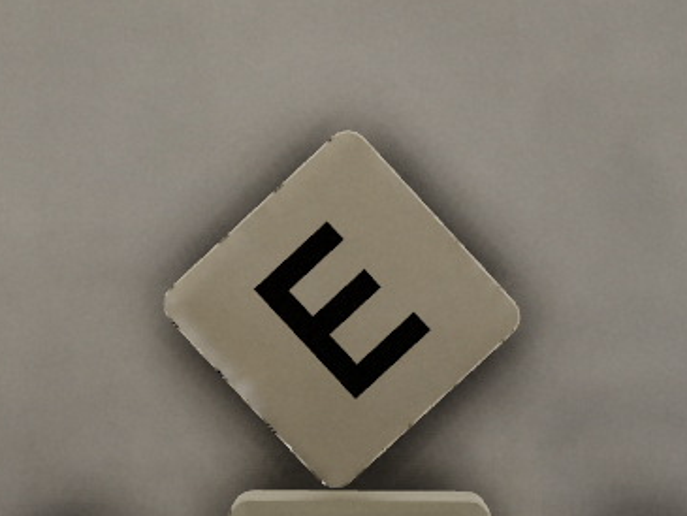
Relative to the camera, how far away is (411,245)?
87 millimetres

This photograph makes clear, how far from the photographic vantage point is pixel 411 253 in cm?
8.7

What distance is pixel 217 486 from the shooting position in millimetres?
92

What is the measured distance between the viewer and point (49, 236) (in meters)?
0.093

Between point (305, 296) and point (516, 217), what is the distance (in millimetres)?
18

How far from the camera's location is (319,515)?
8.6cm

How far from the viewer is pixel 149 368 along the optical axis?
0.092m

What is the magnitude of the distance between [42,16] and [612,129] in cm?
4.4

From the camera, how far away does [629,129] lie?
0.302ft

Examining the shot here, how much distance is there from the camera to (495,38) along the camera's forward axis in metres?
0.093

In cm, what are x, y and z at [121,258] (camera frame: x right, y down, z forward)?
(-1.7, 0.0, 9.3)

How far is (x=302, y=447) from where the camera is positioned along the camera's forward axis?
87 millimetres

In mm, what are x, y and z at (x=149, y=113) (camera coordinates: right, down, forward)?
(-15, -11, 93)

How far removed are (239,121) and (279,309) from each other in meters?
0.016

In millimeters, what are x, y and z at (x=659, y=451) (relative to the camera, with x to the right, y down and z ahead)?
(24, 15, 91)

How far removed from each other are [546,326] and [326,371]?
1.8cm
